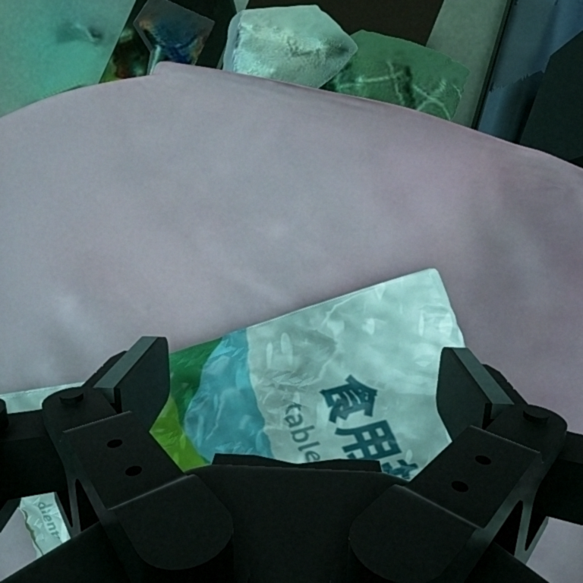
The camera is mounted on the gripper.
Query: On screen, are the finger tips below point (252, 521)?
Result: no
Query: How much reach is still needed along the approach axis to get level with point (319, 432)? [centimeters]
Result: 2.7
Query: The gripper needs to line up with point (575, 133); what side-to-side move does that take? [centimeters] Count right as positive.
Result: +22.4
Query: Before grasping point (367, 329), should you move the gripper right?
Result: yes
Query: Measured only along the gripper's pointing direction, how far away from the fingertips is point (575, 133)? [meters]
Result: 0.287
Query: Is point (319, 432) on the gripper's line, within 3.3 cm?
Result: no
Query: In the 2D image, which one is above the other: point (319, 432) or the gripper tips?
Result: the gripper tips
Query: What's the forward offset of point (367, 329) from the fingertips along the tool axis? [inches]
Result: 1.7
